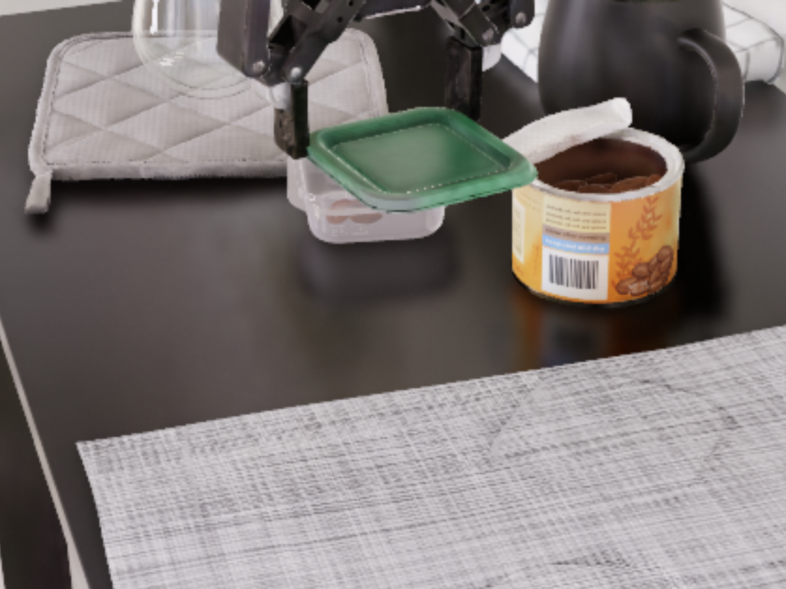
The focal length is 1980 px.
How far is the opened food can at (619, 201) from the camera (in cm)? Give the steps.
Actual size: about 8.3 cm
Edge pixels: (512, 208), (680, 198)
Size in the image = sqrt((680 - 512)^2 + (208 - 198)^2) = 168 px
Depth = focal length * actual size / size in the image = 1980 * 8.3 / 168 = 97.8 cm
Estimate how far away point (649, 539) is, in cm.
81.3
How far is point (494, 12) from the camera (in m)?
0.921
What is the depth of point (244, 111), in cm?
117.6
